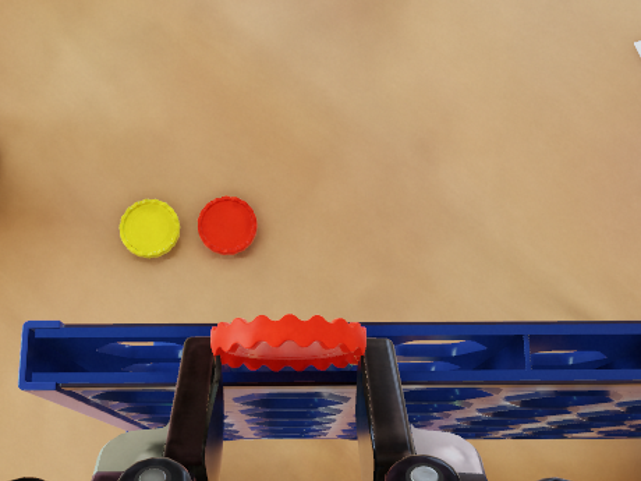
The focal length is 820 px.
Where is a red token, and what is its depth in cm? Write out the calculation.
Position in the image: (286, 335)
Opposite edges: (210, 342), (366, 342)
Size in the image = 366 − 210 = 156 px
Physical size ≈ 3.1 cm
Depth = focal length × physical size / size in the image = 820 × 3.1 / 156 = 16.3 cm
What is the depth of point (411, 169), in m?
0.454
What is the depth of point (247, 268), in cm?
43.9
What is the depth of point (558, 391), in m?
0.199
